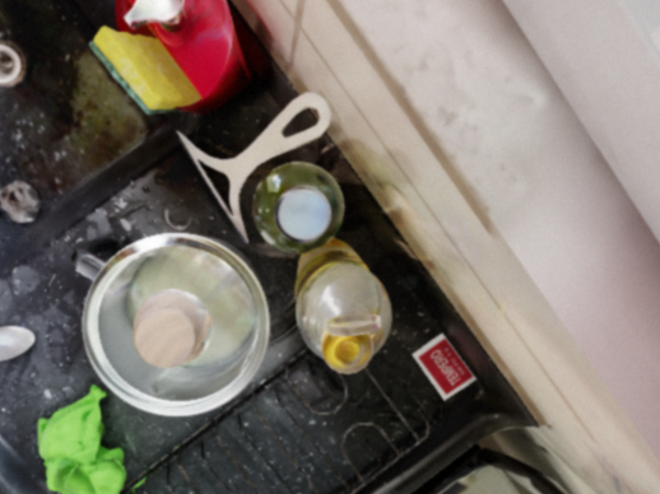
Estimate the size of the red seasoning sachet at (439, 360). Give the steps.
Physical size: about 7.5 cm
Endpoints: (427, 343), (459, 389)
Size in the image = sqrt((459 - 427)^2 + (389 - 343)^2) = 56 px
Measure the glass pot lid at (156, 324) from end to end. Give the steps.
Physical size: about 17.4 cm
Endpoints: (82, 324), (270, 324)
Size in the image = 270 - 82 = 188 px
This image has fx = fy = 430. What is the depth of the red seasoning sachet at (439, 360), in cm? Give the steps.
Depth = focal length * physical size / size in the image = 430 * 7.5 / 56 = 57.6 cm
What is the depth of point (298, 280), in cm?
38.9
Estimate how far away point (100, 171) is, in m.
0.610
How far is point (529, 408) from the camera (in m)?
0.493
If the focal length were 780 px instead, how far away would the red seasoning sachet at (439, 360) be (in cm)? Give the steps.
Depth = focal length * physical size / size in the image = 780 * 7.5 / 56 = 104.5 cm
